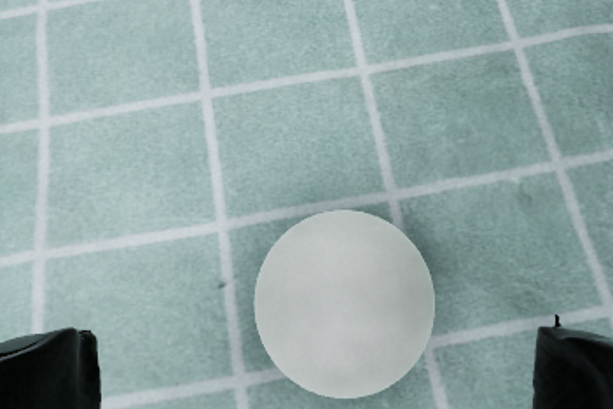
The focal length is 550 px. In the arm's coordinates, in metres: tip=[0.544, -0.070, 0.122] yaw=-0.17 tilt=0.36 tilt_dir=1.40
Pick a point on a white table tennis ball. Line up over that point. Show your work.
White table tennis ball: pixel (374, 292)
Spot straight below the gripper: (326, 375)
Offset right in the image ≈ 0.010 m
Offset up in the image ≈ 0.015 m
Image right, in the arm's axes = (cos(yaw), sin(yaw)) = (cos(-0.17), sin(-0.17)) = (0.986, -0.169)
Image up, in the arm's axes = (-sin(yaw), cos(yaw)) = (0.169, 0.986)
Move = offset right × image right + offset up × image up = 0.010 × (0.986, -0.169) + 0.015 × (0.169, 0.986) = (0.012, 0.013) m
New position = tip + move = (0.544, -0.070) + (0.012, 0.013) = (0.556, -0.057) m
Length of the move = √(0.012² + 0.013²) = 0.018 m
Lined up to begin with (within 0.02 m)? 0.018 < 0.02, so yes
